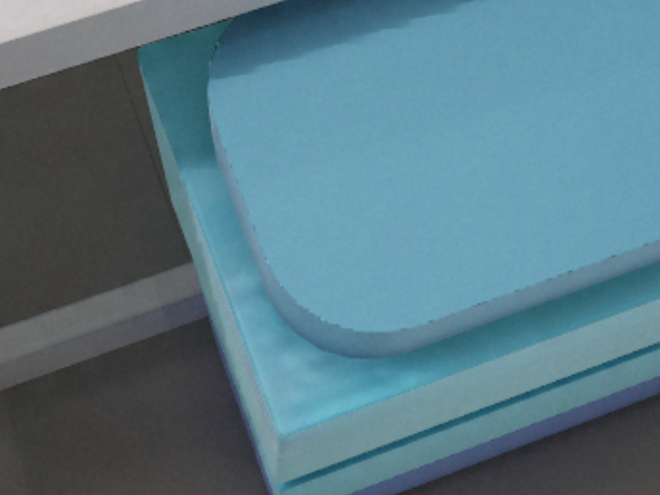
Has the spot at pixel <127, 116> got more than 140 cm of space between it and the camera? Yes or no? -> No.
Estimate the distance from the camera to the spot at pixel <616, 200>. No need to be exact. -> Roughly 36 cm.
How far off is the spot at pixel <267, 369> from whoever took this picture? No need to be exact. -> Roughly 38 cm.
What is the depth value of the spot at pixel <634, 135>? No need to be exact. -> Roughly 37 cm.
